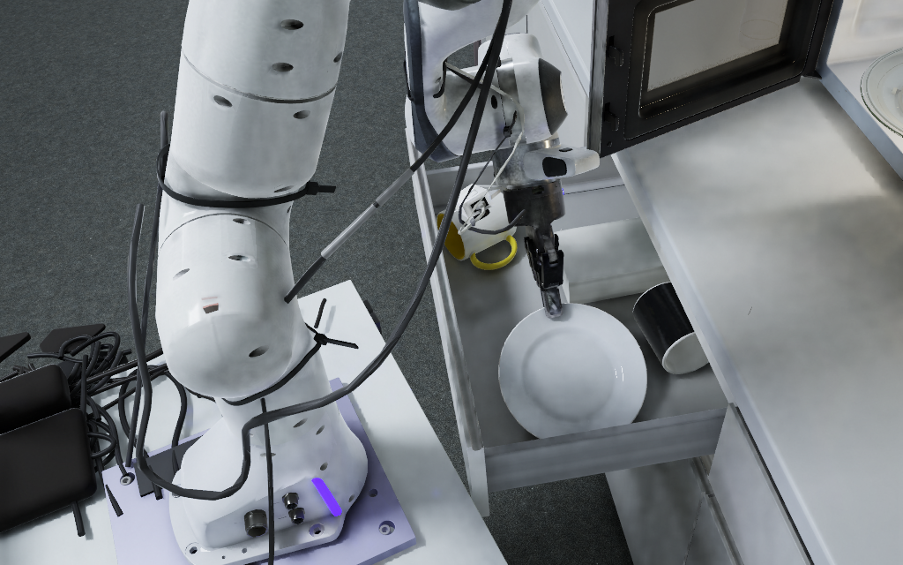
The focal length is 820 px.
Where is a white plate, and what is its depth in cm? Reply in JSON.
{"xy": [556, 372], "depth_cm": 106.0}
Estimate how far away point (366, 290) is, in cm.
221.8
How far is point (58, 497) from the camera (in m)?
0.94
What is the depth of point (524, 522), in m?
1.71
